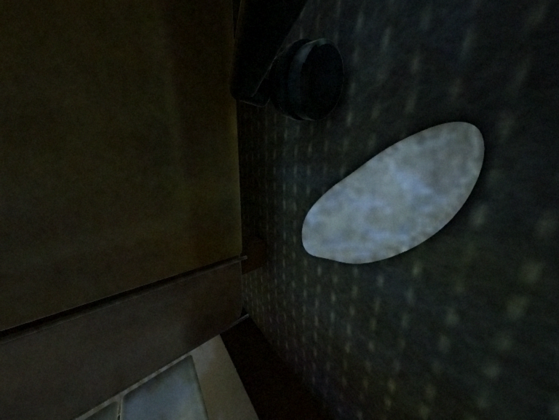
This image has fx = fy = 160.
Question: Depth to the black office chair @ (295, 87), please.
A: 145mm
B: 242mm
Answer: A

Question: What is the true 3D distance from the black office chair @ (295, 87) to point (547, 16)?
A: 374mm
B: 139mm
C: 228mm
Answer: B

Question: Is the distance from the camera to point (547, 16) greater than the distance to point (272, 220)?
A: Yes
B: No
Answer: B

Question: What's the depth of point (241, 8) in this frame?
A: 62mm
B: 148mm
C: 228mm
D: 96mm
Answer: D

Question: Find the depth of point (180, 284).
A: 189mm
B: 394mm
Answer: A

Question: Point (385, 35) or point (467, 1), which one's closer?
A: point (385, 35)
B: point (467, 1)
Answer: B

